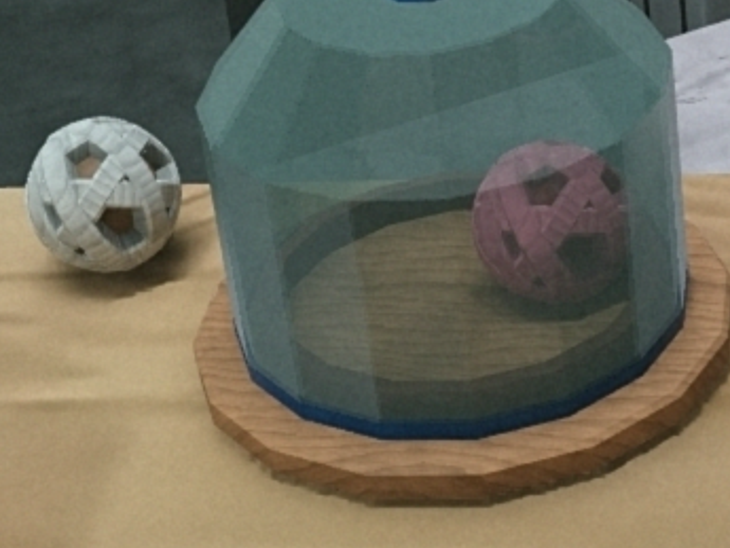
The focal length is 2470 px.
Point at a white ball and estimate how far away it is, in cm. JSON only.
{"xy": [94, 195], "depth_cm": 65.0}
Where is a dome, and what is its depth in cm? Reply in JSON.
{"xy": [458, 221], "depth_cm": 54.9}
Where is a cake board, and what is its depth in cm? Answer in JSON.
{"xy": [250, 422], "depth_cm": 59.1}
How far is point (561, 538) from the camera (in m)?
0.560
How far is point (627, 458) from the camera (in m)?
0.584
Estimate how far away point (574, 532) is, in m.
0.561
